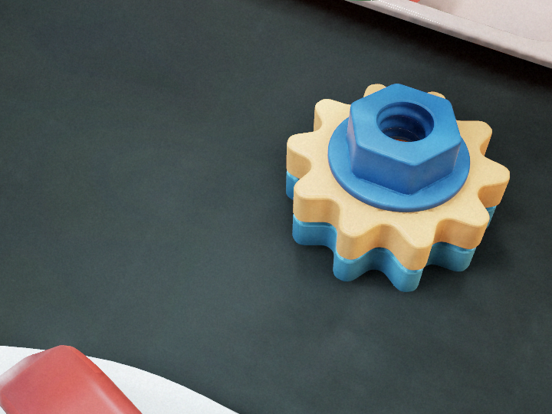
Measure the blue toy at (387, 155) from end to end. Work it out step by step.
True size ≈ 3.0 cm
Edges: (333, 175), (458, 129)
Apparent size = √((458 - 333)² + (175 - 129)²) = 133 px
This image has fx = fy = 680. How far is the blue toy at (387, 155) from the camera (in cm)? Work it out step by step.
Distance = focal length × true size / apparent size = 680 × 3.0 / 133 = 15.3 cm
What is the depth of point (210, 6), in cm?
23.6
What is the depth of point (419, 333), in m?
0.16
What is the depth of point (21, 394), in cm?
7.3
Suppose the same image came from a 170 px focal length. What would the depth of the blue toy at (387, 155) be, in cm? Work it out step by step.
Distance = focal length × true size / apparent size = 170 × 3.0 / 133 = 3.8 cm
